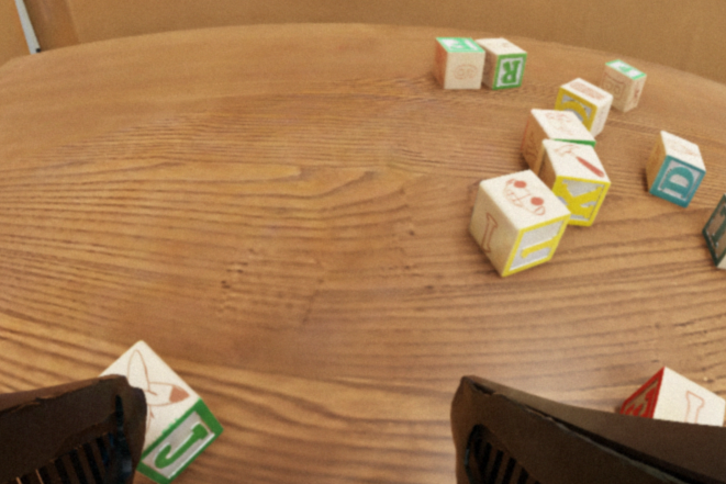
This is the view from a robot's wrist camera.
How far do I need to slide sideways to line up with the cube located at <526, 215>?
Options: 0.087 m to the right | 0.087 m to the left
0.087 m to the right
I need to center on point <0, 371>. Shift left or right?
Options: left | right
left
For point <512, 203>, what's the left/right correction for the gripper?
Options: 0.083 m to the left | 0.083 m to the right
0.083 m to the right
Figure out if the end effector must move up or down in its own image frame to point at the cube located at <526, 215>.
Options: up | down
up
How far in front of the tool tip does the cube located at <526, 215> sit along the gripper's axis, ignoring sideways offset?
Options: 0.020 m | 0.073 m | 0.038 m | 0.139 m
0.073 m
vertical offset, wrist-cam image, gripper line to point <512, 203>
Options: 0.035 m down | 0.035 m up
0.035 m up
